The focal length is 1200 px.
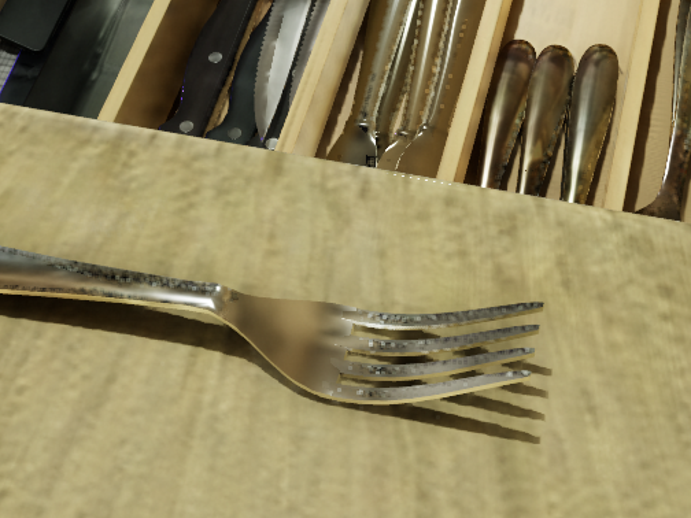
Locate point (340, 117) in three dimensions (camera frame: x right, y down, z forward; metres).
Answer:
(-0.002, -0.057, 0.486)

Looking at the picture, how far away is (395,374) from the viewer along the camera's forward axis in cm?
26.3

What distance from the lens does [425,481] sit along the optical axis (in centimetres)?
25.4

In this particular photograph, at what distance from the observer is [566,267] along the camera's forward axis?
0.930ft

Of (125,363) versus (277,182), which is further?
(277,182)

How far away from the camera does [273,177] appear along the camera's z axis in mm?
302

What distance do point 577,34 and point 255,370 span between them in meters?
0.29

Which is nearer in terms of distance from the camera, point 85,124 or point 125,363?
point 125,363

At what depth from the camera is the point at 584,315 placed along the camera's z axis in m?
0.28

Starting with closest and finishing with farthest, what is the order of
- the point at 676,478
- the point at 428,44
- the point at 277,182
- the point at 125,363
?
the point at 676,478, the point at 125,363, the point at 277,182, the point at 428,44

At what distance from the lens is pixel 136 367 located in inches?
10.69

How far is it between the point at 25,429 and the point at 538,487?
11.3 centimetres

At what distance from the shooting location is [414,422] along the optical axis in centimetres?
26.2

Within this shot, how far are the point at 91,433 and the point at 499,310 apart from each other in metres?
0.09

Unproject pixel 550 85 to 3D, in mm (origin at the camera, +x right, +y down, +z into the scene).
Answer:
(82, -69, 483)

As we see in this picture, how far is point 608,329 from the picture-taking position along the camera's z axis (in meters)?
0.27

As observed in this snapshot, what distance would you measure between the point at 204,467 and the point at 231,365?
2.6 cm
